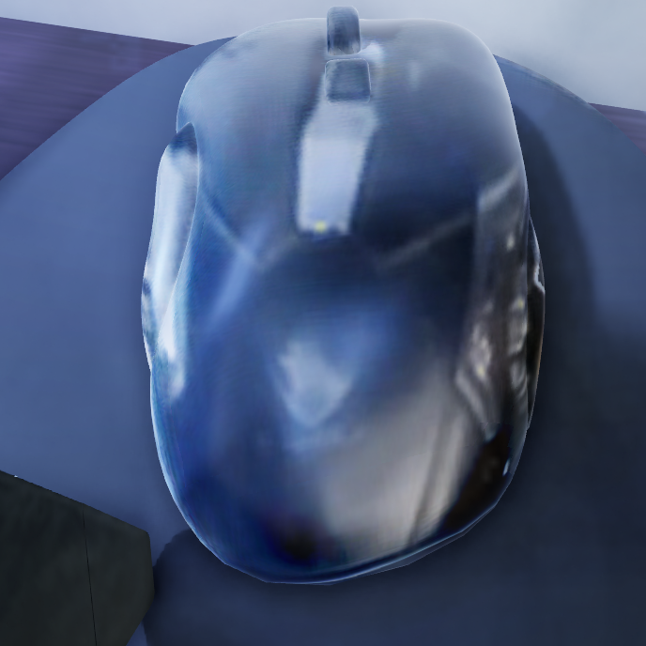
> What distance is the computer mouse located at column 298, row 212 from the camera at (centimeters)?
Looks like 6.3cm.
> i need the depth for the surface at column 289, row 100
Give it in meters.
The surface at column 289, row 100 sits about 0.073m away.
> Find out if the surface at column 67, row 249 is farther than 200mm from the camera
no
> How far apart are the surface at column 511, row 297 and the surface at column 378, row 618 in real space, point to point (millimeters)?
I'd say 54mm.
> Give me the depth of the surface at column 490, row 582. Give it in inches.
It's 2.9in away.
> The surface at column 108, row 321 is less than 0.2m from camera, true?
yes
